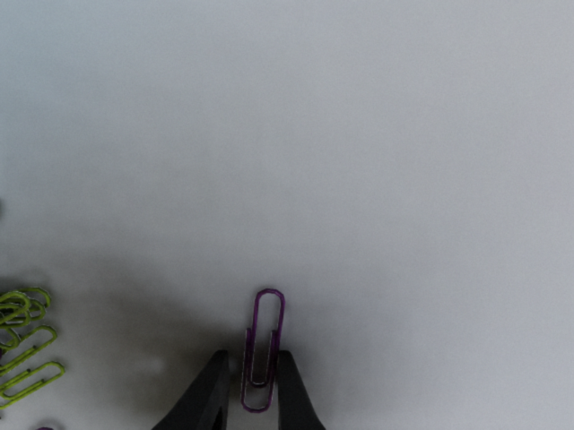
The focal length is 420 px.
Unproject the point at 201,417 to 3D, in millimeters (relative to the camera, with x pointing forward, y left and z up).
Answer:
(89, 18, -43)

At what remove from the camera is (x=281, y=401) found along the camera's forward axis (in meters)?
0.09

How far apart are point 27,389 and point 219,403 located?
0.212 feet

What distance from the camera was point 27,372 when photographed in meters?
0.12

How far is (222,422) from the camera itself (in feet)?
0.37

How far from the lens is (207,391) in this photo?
99 mm

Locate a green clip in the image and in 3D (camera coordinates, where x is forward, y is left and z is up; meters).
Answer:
(34, 388), at (0.128, 0.076, -0.053)

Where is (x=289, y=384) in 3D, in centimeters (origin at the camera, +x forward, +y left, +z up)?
(10.2, -0.1, -4.1)

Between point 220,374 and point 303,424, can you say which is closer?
point 303,424

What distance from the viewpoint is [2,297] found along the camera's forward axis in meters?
0.10

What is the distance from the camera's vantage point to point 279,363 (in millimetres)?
113

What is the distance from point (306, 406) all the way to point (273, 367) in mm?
32

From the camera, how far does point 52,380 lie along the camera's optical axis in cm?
12.6

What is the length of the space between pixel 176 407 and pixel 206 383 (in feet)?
0.04

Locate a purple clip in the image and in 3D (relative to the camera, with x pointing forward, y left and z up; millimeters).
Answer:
(270, 372), at (124, 5, -46)

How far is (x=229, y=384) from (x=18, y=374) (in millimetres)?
62

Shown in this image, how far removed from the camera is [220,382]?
0.357 ft

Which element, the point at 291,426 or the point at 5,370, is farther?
the point at 5,370

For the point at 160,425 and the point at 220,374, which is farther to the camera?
the point at 220,374
